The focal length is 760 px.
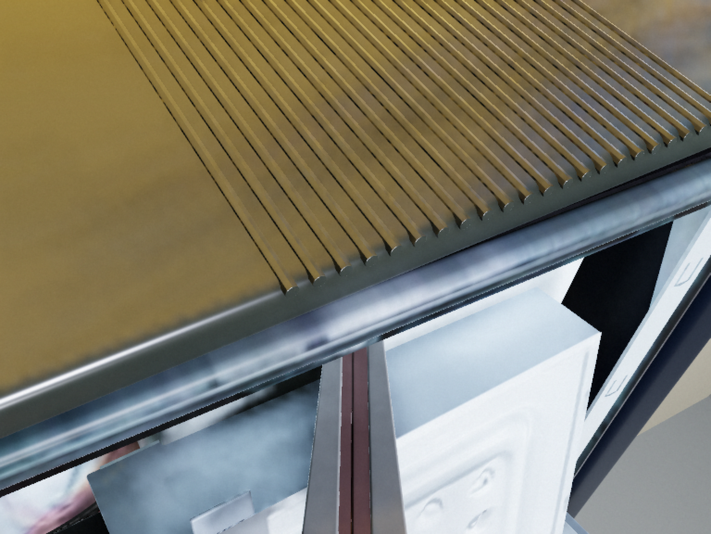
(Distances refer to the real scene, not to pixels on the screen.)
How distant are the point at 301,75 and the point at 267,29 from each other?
0.014 m

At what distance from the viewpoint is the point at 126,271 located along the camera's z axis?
9.3cm

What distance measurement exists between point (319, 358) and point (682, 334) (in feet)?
0.455

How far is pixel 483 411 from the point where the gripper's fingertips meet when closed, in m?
0.031

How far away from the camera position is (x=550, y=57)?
13.7 cm

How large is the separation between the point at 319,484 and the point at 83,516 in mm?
128

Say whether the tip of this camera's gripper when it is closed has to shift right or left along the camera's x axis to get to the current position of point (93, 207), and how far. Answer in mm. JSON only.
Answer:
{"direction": "left", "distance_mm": 34}

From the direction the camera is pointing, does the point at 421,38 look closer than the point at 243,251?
No

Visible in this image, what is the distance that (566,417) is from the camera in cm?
19.4

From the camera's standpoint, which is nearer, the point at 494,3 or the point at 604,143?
the point at 604,143

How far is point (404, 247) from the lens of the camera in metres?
0.103

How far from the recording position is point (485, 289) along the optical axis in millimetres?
115

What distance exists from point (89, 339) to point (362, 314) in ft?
0.117

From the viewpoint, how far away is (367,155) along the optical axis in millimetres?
113

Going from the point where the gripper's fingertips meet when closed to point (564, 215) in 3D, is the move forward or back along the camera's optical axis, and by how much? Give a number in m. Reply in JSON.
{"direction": "back", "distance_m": 0.050}

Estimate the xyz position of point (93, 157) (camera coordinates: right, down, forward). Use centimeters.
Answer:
(-3.7, -1.5, 10.6)

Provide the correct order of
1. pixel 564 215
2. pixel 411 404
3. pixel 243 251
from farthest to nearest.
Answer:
1. pixel 411 404
2. pixel 564 215
3. pixel 243 251

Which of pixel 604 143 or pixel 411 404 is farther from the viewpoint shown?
pixel 411 404

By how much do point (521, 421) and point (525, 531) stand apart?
0.051m

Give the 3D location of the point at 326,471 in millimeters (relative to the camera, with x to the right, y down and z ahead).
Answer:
(-5, 35, 131)

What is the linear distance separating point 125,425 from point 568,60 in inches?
3.89

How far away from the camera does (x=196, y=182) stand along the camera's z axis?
0.105 metres

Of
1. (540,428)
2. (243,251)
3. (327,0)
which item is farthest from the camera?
(540,428)

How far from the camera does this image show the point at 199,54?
126 millimetres

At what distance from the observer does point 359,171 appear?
4.34 inches

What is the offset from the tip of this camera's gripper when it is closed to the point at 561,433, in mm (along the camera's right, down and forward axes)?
(54, 20, 26)

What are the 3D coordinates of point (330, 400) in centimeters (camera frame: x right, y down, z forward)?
(-0.5, 2.6, 14.6)
